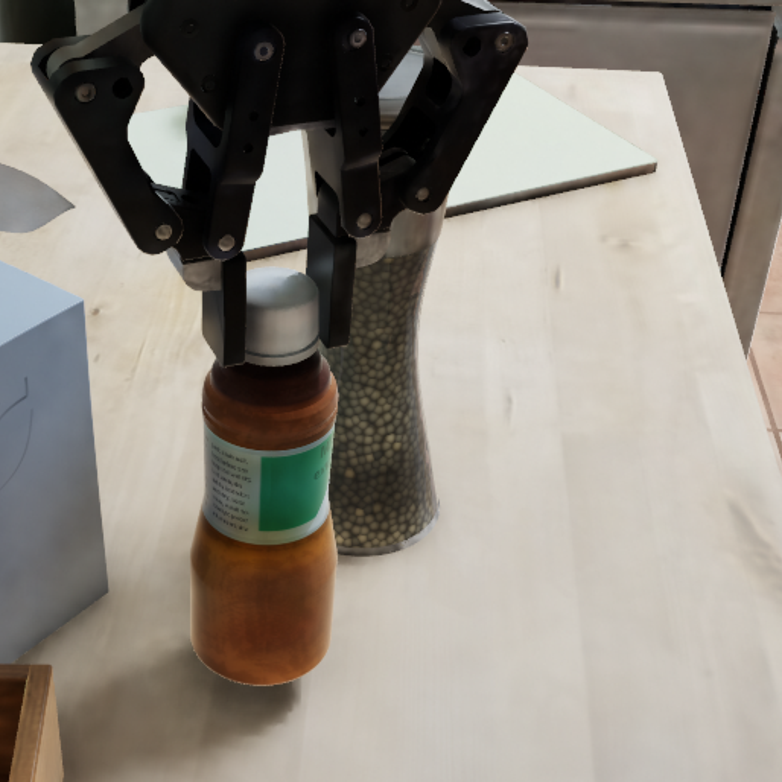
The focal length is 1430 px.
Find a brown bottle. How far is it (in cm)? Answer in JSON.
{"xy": [242, 575], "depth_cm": 47.3}
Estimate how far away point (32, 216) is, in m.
0.45
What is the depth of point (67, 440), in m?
0.51
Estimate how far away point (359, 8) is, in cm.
37.7
